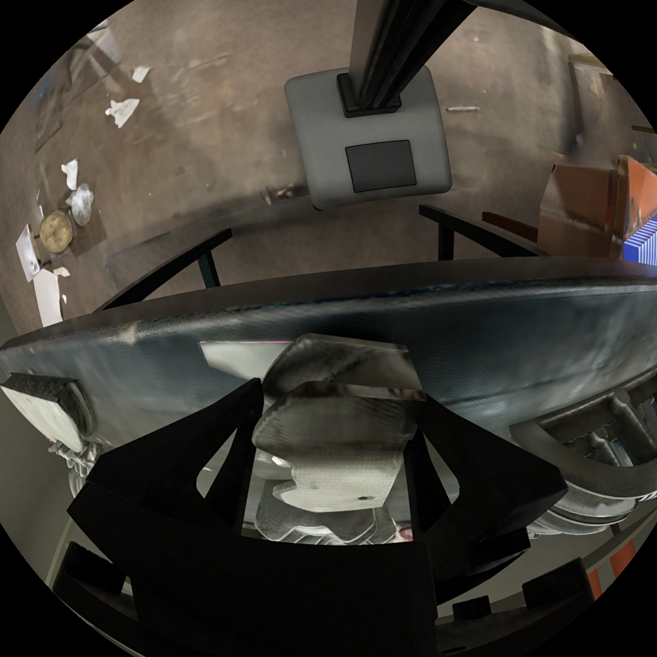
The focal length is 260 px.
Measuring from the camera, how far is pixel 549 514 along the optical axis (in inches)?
5.54

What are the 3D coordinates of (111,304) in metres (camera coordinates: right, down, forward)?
(-0.421, -0.047, 0.388)

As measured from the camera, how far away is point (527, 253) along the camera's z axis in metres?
0.340

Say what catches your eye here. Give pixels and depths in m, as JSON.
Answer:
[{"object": "half disc plate", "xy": [65, 409], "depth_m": 0.131}, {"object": "bracket block", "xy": [348, 389], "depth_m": 0.080}, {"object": "round beige disc", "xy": [52, 224], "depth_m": 0.783}]

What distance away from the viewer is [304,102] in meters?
0.576

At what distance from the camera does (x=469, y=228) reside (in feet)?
1.772

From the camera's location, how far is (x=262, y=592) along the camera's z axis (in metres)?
0.024

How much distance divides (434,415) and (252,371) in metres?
0.091

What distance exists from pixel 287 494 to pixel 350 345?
9.3 centimetres

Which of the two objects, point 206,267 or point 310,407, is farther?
point 206,267

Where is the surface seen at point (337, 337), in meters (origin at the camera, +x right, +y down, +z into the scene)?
(0.004, 0.004, 0.104)

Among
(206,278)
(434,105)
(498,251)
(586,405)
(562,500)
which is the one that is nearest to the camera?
(562,500)

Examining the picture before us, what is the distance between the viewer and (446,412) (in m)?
0.073

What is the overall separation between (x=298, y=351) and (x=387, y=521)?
18.1 cm

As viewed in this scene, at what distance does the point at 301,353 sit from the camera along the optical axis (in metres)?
0.103

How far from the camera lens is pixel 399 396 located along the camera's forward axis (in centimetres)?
8.1

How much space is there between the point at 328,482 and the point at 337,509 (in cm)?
4.5

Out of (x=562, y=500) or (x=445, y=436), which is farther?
(x=562, y=500)
